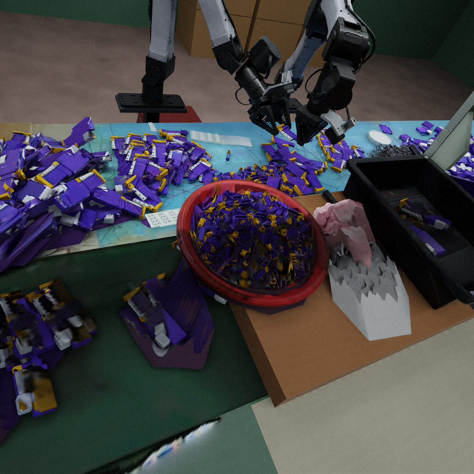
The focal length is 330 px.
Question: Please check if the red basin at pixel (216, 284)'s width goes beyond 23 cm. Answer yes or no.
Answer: Yes

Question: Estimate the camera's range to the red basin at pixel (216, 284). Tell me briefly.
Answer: Estimated at 56.9 cm.

